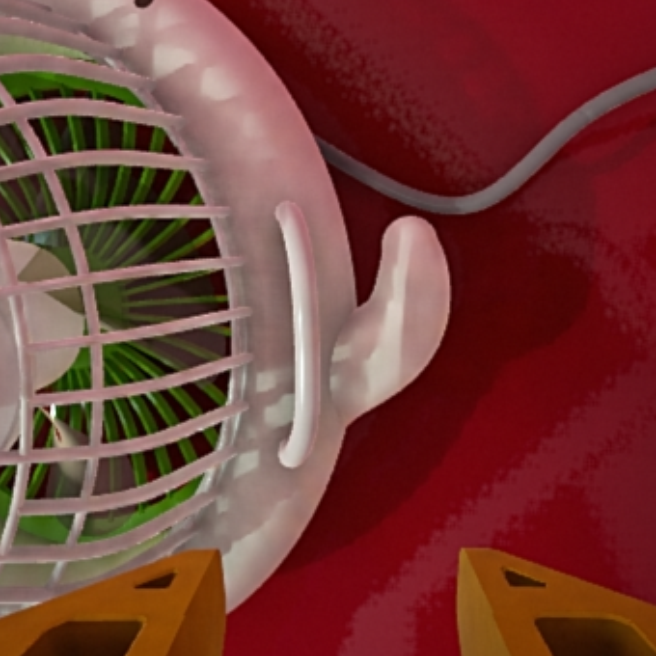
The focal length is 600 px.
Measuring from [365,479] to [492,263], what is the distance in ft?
0.316

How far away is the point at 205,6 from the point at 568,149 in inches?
5.00

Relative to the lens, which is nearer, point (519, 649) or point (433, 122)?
point (519, 649)

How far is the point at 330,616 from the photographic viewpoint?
0.821 ft

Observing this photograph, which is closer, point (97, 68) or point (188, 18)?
point (97, 68)

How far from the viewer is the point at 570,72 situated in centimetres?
20.1

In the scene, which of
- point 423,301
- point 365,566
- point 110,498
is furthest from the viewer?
point 365,566

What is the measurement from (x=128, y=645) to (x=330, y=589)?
191mm

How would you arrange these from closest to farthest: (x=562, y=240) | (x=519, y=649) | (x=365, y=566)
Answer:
(x=519, y=649) < (x=562, y=240) < (x=365, y=566)

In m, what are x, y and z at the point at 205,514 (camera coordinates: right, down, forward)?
(-0.037, 0.056, 0.184)

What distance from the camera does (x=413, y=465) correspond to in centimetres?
23.3

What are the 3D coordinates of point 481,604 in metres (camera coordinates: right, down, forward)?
(0.019, 0.034, 0.077)

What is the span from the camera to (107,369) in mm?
247

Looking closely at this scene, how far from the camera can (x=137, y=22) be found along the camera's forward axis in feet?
0.556

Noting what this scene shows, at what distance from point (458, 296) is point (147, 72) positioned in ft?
0.417

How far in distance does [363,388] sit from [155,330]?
0.065 meters

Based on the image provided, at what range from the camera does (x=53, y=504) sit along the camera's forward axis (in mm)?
129

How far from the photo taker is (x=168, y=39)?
16.8cm

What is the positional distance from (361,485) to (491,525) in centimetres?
5.0

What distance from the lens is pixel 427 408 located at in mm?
229

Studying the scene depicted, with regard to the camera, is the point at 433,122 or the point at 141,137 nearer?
the point at 433,122

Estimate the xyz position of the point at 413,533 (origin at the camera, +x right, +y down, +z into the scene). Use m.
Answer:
(0.033, 0.079, 0.237)

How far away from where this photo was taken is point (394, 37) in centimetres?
21.4
